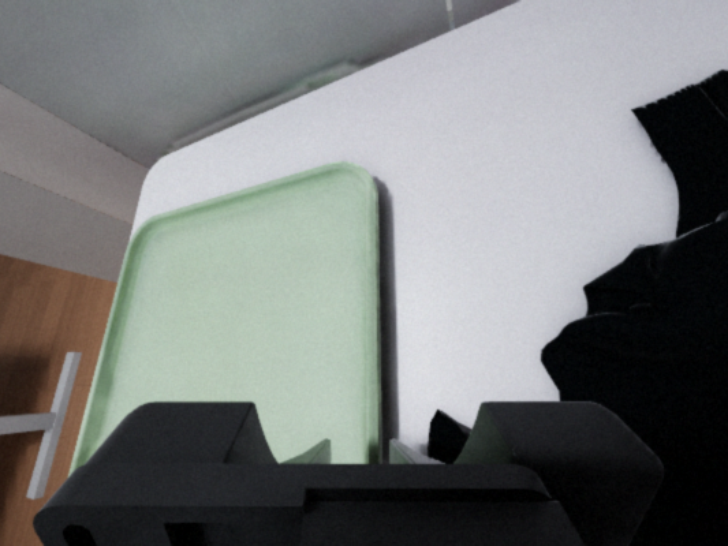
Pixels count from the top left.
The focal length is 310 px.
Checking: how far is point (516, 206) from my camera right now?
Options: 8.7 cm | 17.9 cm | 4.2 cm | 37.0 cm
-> 17.9 cm
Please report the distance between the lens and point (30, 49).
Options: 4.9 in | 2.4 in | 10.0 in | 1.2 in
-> 10.0 in
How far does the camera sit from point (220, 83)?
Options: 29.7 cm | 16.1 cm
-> 29.7 cm
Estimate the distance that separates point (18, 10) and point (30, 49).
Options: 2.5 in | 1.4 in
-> 1.4 in
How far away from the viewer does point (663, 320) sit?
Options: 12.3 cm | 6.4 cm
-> 12.3 cm
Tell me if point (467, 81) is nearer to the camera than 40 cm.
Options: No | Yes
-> Yes
